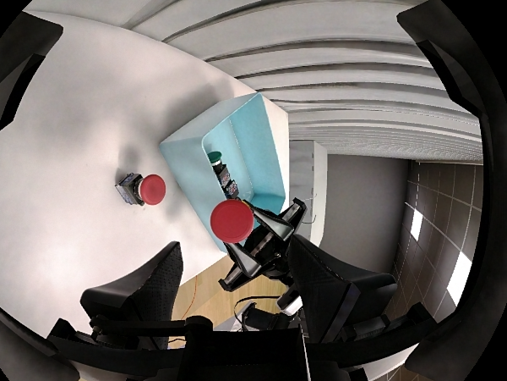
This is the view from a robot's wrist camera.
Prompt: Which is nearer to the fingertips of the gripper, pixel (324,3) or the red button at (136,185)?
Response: The red button at (136,185)

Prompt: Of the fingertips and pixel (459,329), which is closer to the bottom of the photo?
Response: Pixel (459,329)

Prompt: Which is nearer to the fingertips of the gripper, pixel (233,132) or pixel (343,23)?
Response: Pixel (343,23)

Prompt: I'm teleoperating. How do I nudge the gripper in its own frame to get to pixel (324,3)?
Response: Right by 11.5 cm, up by 25.6 cm, forward by 11.8 cm

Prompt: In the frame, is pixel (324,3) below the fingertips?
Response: No

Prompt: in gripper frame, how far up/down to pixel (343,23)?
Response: Up by 25.1 cm

